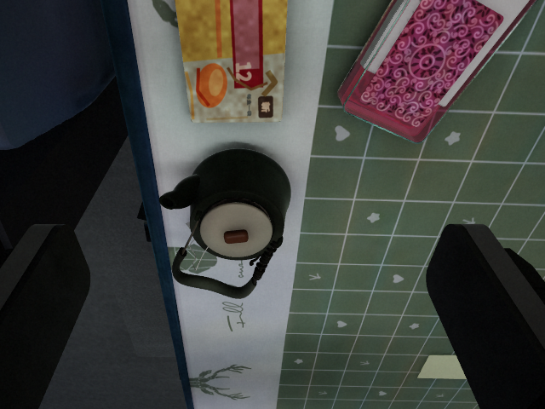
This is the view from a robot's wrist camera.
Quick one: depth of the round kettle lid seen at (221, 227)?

approximately 30.7 cm

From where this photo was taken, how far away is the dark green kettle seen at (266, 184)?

approximately 30.9 cm

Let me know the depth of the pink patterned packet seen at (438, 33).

approximately 26.2 cm

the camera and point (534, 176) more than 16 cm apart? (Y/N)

Y

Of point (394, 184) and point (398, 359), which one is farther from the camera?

point (398, 359)

